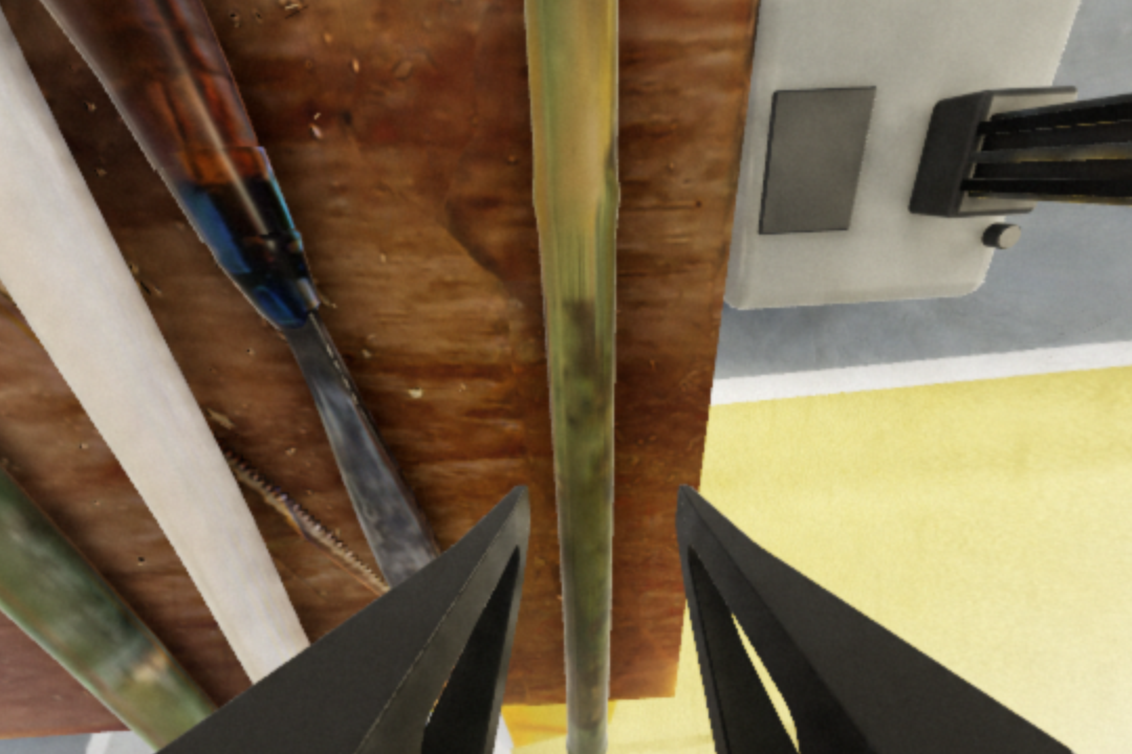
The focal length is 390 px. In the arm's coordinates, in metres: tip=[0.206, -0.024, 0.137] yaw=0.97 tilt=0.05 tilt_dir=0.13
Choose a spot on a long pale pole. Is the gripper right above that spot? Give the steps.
Long pale pole: at (15, 141)
Spot straight below the gripper: (597, 411)
Gap right in the image ≈ -0.160 m
Gap up in the image ≈ 0.089 m
Image right, in the arm's axes = (cos(yaw), sin(yaw)) = (cos(0.97), sin(0.97)) = (0.565, 0.825)
Image up, in the arm's axes = (-sin(yaw), cos(yaw)) = (-0.825, 0.565)
Move = gap right · image right + gap up · image up = -0.160 · (0.565, 0.825) + 0.089 · (-0.825, 0.565) = (-0.164, -0.082) m
New position = tip + move = (0.206, -0.024) + (-0.164, -0.082) = (0.042, -0.106) m
Length of the move = √((-0.164)² + (-0.082)²) = 0.183 m
Lined up (within 0.02 m)? 0.183 ≥ 0.02, so no
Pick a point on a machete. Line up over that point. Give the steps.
Machete: at (156, 49)
Spot straight below the gripper: (597, 411)
Gap right in the image ≈ -0.115 m
Gap up in the image ≈ 0.111 m
Image right, in the arm's axes = (cos(yaw), sin(yaw)) = (cos(0.97), sin(0.97)) = (0.565, 0.825)
Image up, in the arm's axes = (-sin(yaw), cos(yaw)) = (-0.825, 0.565)
Move = gap right · image right + gap up · image up = -0.115 · (0.565, 0.825) + 0.111 · (-0.825, 0.565) = (-0.157, -0.032) m
New position = tip + move = (0.206, -0.024) + (-0.157, -0.032) = (0.049, -0.056) m
Length of the move = √((-0.157)² + (-0.032)²) = 0.160 m
Lined up before moving (within 0.02 m)? 0.160 ≥ 0.02, so no
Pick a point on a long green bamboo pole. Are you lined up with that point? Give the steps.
Long green bamboo pole: at (24, 585)
Spot straight below the gripper: (597, 411)
Gap right in the image ≈ -0.255 m
Gap up in the image ≈ -0.088 m
Image right, in the arm's axes = (cos(yaw), sin(yaw)) = (cos(0.97), sin(0.97)) = (0.565, 0.825)
Image up, in the arm's axes = (-sin(yaw), cos(yaw)) = (-0.825, 0.565)
Move = gap right · image right + gap up · image up = -0.255 · (0.565, 0.825) + (-0.088) · (-0.825, 0.565) = (-0.071, -0.260) m
New position = tip + move = (0.206, -0.024) + (-0.071, -0.260) = (0.135, -0.284) m
Length of the move = √((-0.071)² + (-0.260)²) = 0.270 m
Lined up (within 0.02 m)? 0.270 ≥ 0.02, so no
